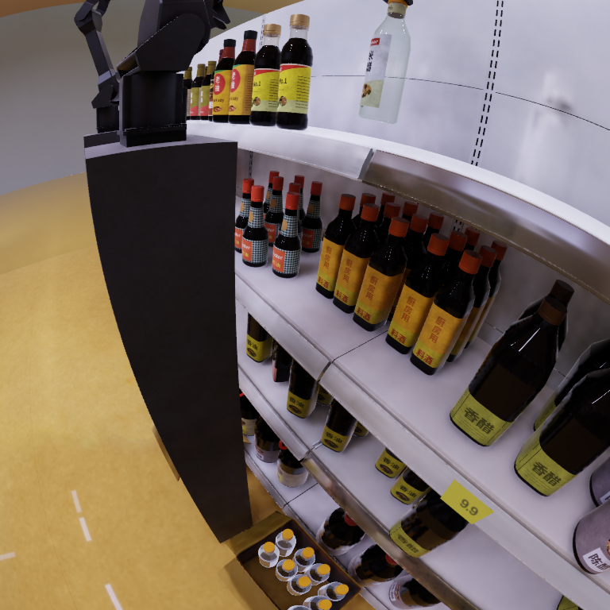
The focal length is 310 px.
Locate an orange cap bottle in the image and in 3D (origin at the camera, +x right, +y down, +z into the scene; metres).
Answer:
[282, 544], at (-0.067, 0.708, 0.727)

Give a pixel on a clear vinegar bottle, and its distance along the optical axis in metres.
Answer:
(388, 40), 0.354 metres

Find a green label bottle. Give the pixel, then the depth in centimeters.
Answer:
(570,453), 27.0 centimeters

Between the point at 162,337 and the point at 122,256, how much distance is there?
10.8 centimetres

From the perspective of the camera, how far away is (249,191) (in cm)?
76.5

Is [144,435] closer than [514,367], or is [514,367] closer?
[514,367]

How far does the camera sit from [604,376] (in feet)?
0.83

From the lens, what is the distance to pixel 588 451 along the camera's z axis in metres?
0.25

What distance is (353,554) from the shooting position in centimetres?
75.0

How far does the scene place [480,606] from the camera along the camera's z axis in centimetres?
36.4

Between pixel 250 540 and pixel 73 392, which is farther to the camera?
pixel 73 392

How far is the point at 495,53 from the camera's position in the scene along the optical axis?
0.39 m

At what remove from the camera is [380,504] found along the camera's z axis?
603 millimetres

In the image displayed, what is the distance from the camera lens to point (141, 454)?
1063mm

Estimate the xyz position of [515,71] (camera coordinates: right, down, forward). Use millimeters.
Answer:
(404, -449, 376)

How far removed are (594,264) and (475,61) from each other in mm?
538

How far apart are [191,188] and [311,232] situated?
616 millimetres

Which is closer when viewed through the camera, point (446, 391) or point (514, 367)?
point (514, 367)

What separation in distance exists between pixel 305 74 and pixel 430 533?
84.7cm

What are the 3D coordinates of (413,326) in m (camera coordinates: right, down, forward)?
(0.192, 0.039, 0.527)
